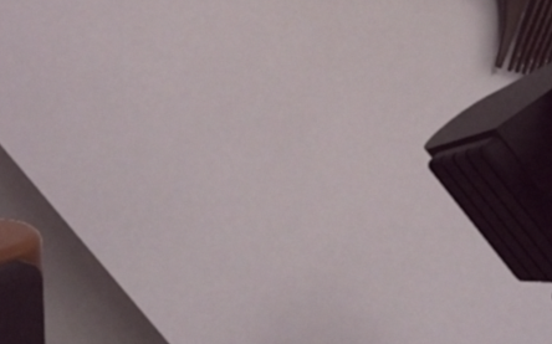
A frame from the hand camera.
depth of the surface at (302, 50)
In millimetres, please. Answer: 249
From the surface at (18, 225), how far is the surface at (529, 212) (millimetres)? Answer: 67
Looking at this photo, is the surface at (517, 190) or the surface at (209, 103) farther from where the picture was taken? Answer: surface at (209, 103)
